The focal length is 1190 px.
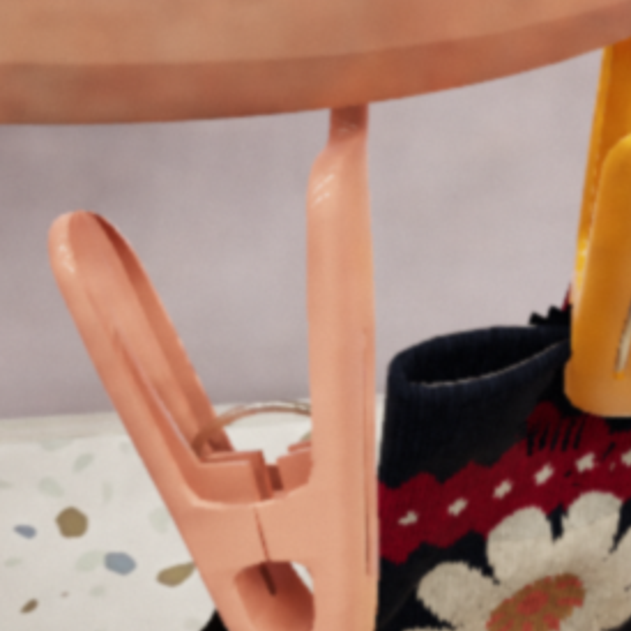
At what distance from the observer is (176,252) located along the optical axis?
0.575m

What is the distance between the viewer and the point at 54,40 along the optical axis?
10.1 centimetres

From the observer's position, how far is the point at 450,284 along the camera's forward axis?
61.4cm

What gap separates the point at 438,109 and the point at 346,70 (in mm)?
441

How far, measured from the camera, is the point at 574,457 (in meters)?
0.199

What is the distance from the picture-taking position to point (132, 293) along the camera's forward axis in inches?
5.52

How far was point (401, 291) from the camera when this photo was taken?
61.2 cm

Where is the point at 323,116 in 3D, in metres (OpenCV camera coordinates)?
(0.004, -0.092, 0.540)

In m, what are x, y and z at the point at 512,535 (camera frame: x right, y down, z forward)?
(0.034, 0.037, 0.205)

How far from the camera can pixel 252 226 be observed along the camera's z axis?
57.3cm

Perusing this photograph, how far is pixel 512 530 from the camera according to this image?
20.5 cm

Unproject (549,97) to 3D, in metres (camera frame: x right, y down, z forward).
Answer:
(0.110, -0.103, 0.551)

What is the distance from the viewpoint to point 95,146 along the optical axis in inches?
20.95
